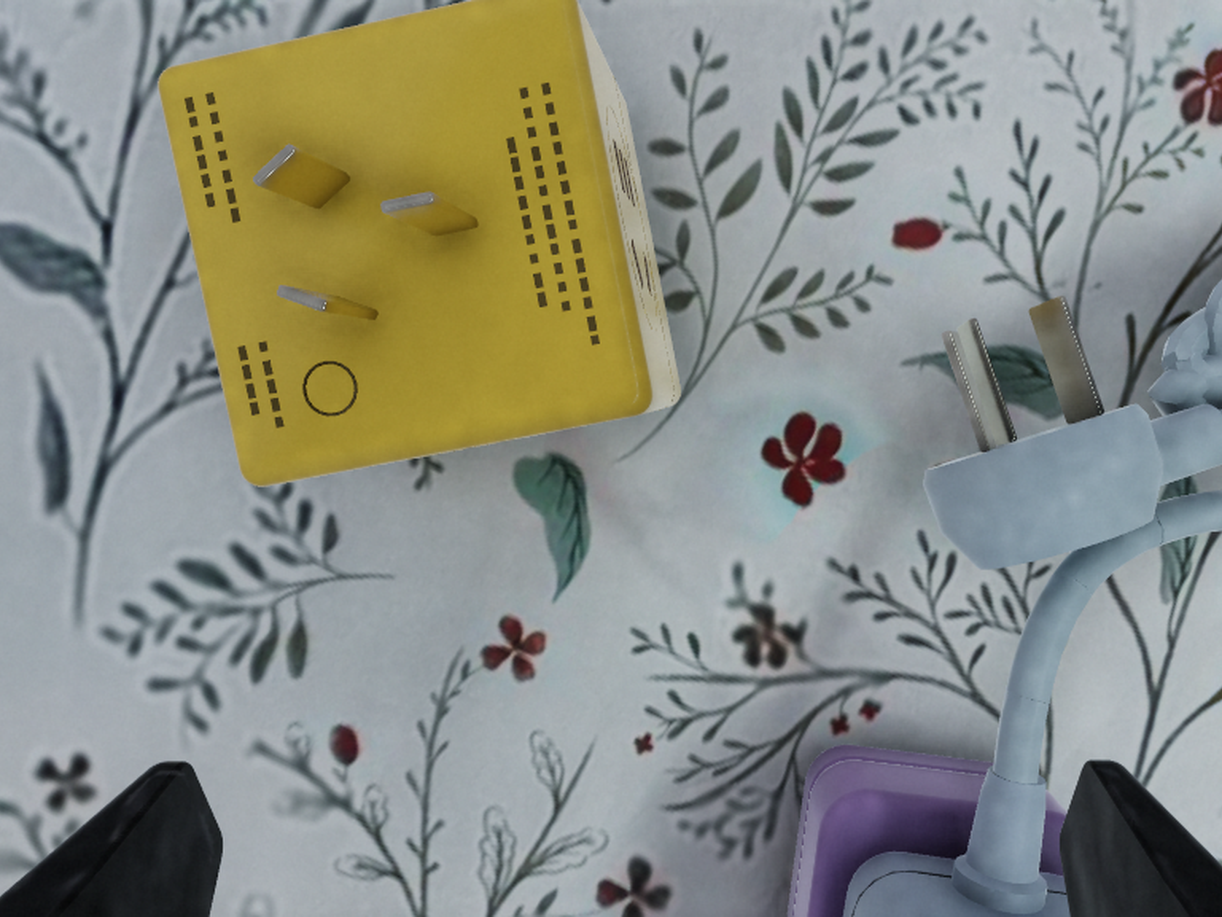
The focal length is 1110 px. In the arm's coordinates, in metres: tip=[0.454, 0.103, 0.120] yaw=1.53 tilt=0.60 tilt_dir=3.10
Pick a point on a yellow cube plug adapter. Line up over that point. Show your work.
Yellow cube plug adapter: pixel (465, 263)
Where the gripper would land: (663, 601)
Gap right in the picture ≈ -0.025 m
Gap up in the picture ≈ 0.058 m
Picture right, in the arm's axes = (cos(yaw), sin(yaw)) = (cos(1.53), sin(1.53)) = (0.041, 0.999)
Picture up, in the arm's axes = (-sin(yaw), cos(yaw)) = (-0.999, 0.041)
Move = gap right × picture right + gap up × picture up = -0.025 × (0.041, 0.999) + 0.058 × (-0.999, 0.041) = (-0.059, -0.023) m
New position = tip + move = (0.454, 0.103) + (-0.059, -0.023) = (0.395, 0.080) m
Length of the move = √((-0.059)² + (-0.023)²) = 0.063 m
Lined up before moving (within 0.02 m)? 0.063 ≥ 0.02, so no
